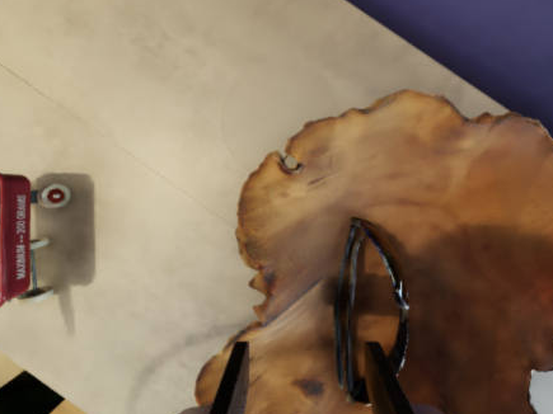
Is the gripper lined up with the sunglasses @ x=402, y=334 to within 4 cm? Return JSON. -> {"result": false}
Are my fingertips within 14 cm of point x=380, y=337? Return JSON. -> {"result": true}
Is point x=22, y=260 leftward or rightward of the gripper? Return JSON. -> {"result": "left"}
